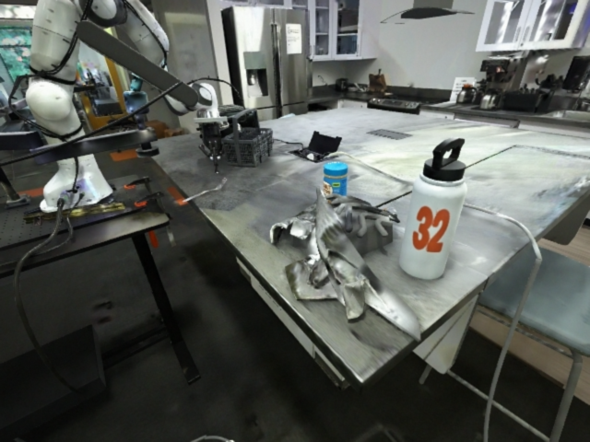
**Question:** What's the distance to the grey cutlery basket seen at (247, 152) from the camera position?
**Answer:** about 3.9 feet

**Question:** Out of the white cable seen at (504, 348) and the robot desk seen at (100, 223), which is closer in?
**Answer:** the white cable

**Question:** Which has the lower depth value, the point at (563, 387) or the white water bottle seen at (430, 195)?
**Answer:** the white water bottle seen at (430, 195)

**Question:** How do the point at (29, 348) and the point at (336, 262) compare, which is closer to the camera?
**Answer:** the point at (336, 262)

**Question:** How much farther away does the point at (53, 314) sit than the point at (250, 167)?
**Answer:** about 1.9 feet

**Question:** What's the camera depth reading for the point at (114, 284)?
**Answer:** about 6.7 feet

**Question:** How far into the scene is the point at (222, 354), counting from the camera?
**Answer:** about 5.0 feet

